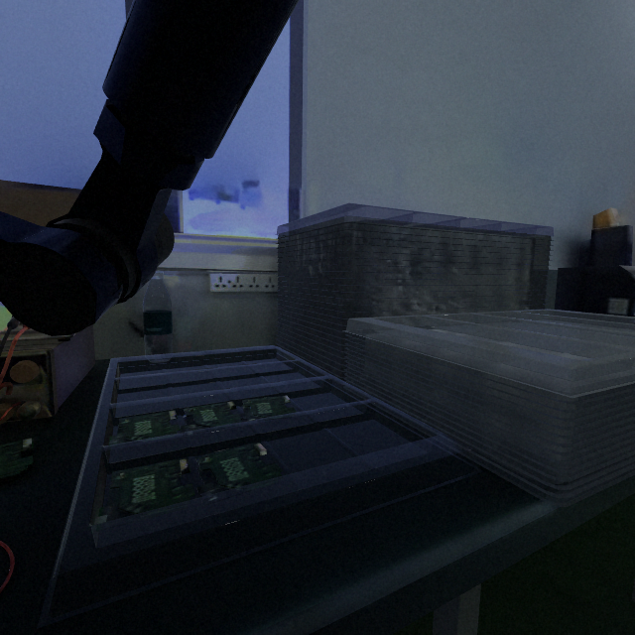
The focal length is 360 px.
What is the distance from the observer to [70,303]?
0.684 ft

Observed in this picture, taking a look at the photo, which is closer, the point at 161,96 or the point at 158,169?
the point at 161,96

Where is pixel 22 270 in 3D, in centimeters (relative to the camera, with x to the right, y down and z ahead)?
(-16.5, -2.6, 19.9)

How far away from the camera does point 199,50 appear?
171 millimetres

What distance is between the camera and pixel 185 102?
0.604ft

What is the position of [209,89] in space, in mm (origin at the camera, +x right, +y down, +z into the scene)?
(-56, -118, 184)

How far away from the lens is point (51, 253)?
19.5 centimetres

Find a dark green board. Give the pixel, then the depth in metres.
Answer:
[20, 463], 0.364 metres

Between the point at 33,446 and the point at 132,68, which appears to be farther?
the point at 33,446

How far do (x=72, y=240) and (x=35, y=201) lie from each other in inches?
25.83

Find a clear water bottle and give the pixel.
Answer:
(162, 323)

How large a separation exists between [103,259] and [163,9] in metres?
0.14

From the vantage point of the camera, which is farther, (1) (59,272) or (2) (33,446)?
(2) (33,446)

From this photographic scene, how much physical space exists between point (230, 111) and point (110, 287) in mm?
129

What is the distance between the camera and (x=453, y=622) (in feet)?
1.46

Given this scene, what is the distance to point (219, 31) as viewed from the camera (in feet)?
0.55

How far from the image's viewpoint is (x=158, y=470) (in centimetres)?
35.2

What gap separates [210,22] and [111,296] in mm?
161

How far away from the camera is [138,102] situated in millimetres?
182
